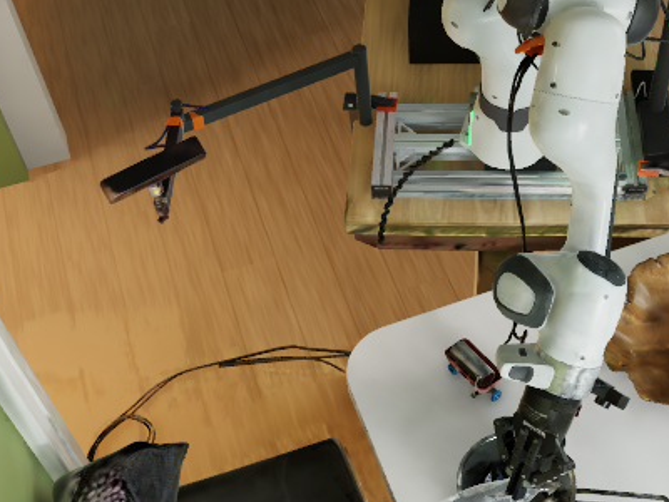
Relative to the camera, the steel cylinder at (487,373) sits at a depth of 1.73 m.
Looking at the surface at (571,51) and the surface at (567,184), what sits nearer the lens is the surface at (571,51).
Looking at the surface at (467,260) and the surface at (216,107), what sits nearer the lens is the surface at (216,107).
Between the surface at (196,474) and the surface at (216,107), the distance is 1.00 m.
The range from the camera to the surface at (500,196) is 2.02 m.
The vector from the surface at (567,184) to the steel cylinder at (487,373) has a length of 0.45 m.
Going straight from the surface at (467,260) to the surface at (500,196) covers 0.88 m.
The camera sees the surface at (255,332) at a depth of 2.81 m.
